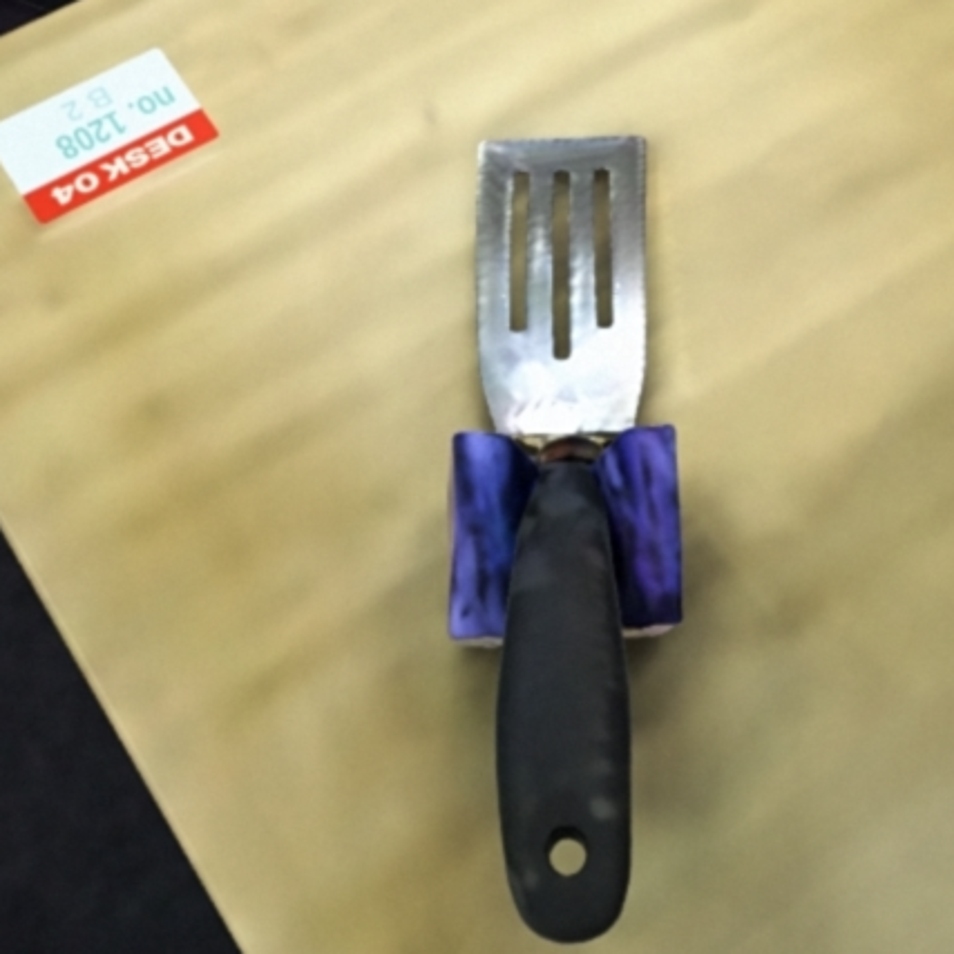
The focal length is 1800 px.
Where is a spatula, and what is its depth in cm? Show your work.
Pixel: (521, 546)
Endpoints: (449, 540), (680, 540)
Size in pixels = 680 - 449 = 231 px
Actual size ~ 4.8 cm
Distance = focal length * actual size / size in pixels = 1800 * 4.8 / 231 = 37.4 cm
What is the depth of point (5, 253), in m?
0.46
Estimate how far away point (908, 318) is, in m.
0.46
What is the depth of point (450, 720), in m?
0.40
